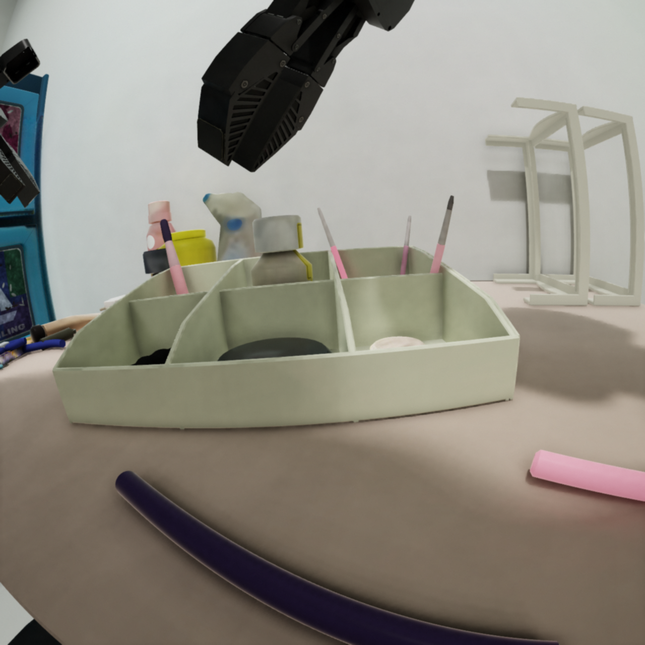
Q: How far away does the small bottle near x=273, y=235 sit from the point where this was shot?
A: 0.217 metres
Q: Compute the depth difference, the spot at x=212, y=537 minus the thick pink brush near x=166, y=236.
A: -0.203 metres
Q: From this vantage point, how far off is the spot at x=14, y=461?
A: 0.094 metres
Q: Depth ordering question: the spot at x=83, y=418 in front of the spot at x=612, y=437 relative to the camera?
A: no
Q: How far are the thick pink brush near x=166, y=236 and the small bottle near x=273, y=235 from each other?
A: 0.120 metres
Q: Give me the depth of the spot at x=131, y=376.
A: 0.125 metres
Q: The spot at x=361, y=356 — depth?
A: 0.124 metres
